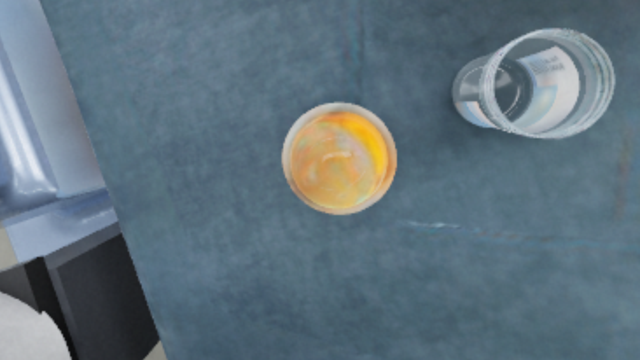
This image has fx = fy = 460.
closest to lens, the spot at pixel 413,235 or the clear jar at 572,77	clear jar at 572,77
lens-to-orange jelly at 329,151 distance (centimetres)	32.1
closer one (the spot at pixel 326,196, the spot at pixel 184,212)	spot at pixel 326,196
depth of the spot at pixel 193,170 (centimetres)	38.6
camera range to the spot at pixel 173,320 (centimetres)	40.9
the spot at pixel 187,131 distance to camera (centimetres)	38.1
